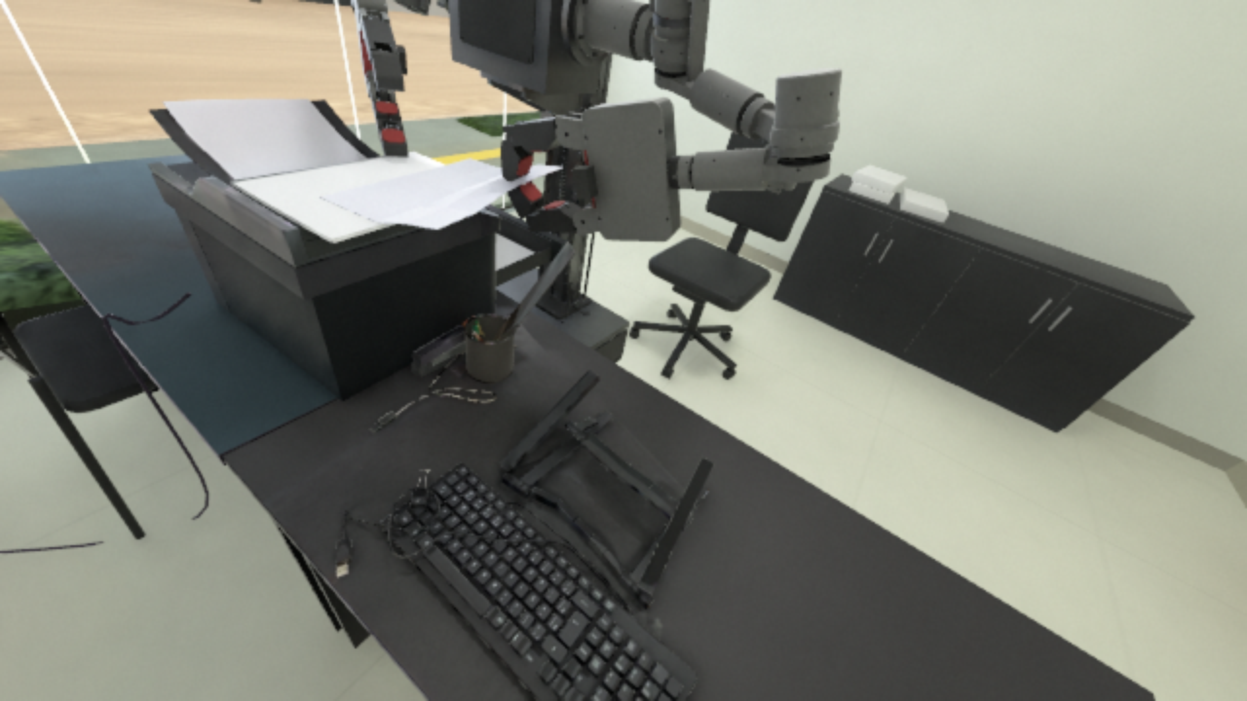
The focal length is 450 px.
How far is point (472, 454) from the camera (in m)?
0.712
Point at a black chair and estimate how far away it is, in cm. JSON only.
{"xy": [67, 341], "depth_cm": 107.2}
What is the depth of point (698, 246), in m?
2.125
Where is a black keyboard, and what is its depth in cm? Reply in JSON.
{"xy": [569, 647], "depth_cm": 51.4}
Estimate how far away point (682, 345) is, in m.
2.127
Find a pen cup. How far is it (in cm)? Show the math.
Location: (499, 363)
Edges: (490, 313), (490, 383)
Span in pixels = 383 - 313 = 70 px
Real span ≈ 13.2 cm
Distance from the camera = focal length · real span / span in pixels = 450 · 13.2 / 70 = 84.9 cm
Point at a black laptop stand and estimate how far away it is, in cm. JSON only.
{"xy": [642, 579], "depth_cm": 57.9}
